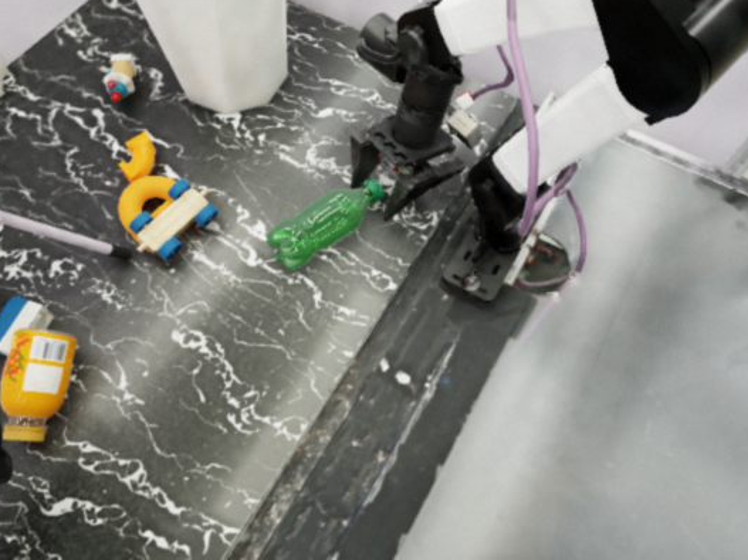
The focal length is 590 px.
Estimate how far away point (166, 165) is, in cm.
82.4
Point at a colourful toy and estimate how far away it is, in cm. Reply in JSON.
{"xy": [171, 216], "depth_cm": 74.0}
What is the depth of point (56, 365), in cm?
63.3
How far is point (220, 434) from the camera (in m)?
0.656
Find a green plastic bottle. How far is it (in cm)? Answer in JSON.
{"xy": [324, 217], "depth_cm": 71.9}
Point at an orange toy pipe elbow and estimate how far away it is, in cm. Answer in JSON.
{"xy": [141, 155], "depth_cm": 79.4}
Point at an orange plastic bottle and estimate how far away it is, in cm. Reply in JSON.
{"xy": [30, 403], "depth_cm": 61.3}
